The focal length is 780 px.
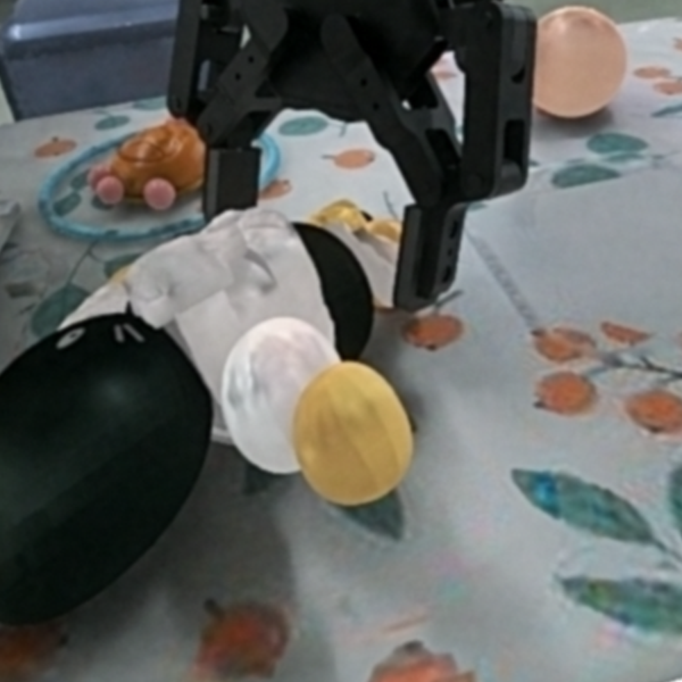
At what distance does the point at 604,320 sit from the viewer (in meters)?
0.30

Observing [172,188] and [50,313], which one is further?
[172,188]

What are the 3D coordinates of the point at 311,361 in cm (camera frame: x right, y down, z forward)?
(-0.7, 0.5, 20.7)

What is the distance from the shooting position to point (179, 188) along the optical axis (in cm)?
41.8

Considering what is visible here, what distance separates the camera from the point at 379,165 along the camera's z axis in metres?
0.43

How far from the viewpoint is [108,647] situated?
0.23 meters

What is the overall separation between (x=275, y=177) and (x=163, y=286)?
21.4 cm

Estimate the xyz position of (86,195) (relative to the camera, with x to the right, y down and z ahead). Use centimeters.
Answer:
(-14.0, -8.2, 44.0)

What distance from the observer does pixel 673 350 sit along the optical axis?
0.928 ft

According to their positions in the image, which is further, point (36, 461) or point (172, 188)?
point (172, 188)

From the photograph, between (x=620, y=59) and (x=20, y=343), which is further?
(x=620, y=59)

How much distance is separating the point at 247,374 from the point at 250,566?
0.07 metres

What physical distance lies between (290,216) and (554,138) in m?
0.16

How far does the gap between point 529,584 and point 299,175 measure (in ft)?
0.89

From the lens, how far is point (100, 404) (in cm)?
20.9

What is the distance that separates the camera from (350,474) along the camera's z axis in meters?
0.18

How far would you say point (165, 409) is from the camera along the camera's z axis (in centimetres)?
21.5
